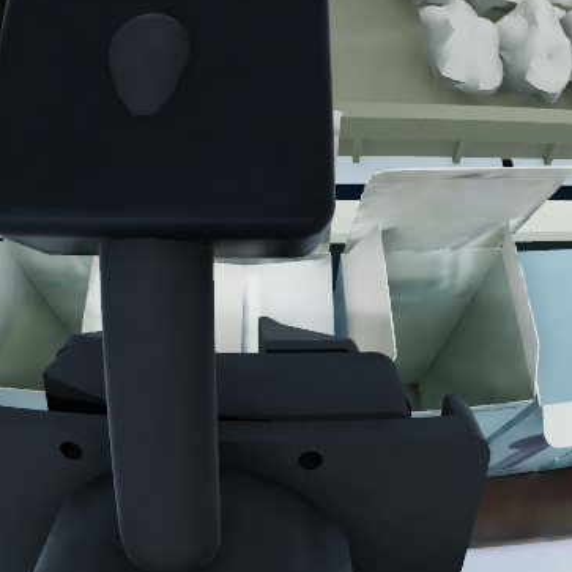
The camera sees pixel <104, 183> at a depth of 6.1cm.
Relative to the camera, pixel <29, 194> sits at a depth of 6.1cm.
The nearer to the camera, of pixel <525, 375> and pixel <259, 182>, is pixel <259, 182>.
Pixel <371, 375> lies at roughly 11.1cm from the camera.
The real-world distance between pixel <259, 182> and pixel <104, 183> is approximately 1.6cm.
Weighing pixel <470, 161> against pixel <435, 185> for camera distance, the nearer is pixel <435, 185>.
